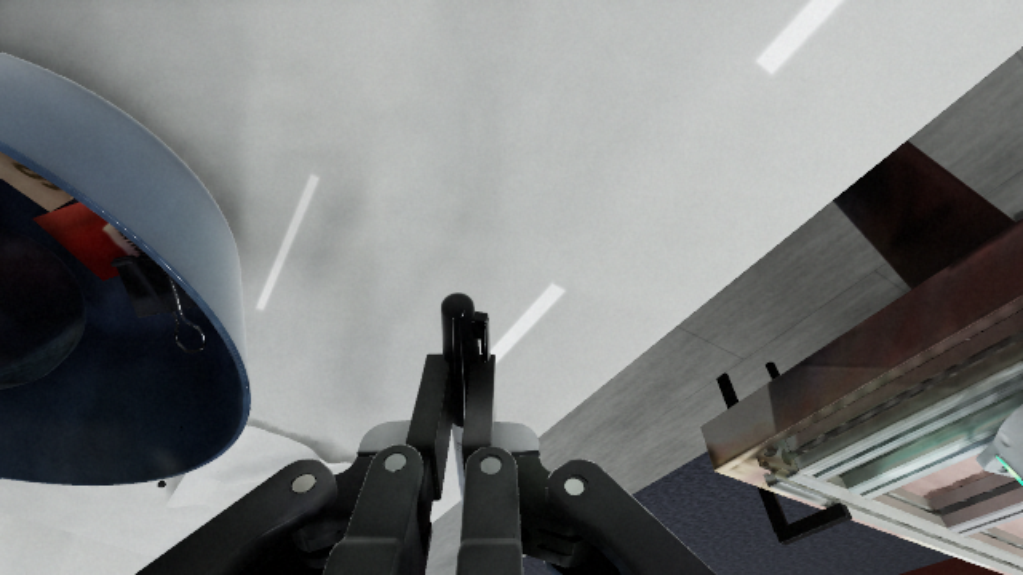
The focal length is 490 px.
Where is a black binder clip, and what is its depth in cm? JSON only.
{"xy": [165, 291], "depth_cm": 19.2}
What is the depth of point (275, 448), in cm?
29.9
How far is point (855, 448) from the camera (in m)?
0.46
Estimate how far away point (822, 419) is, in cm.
48.9
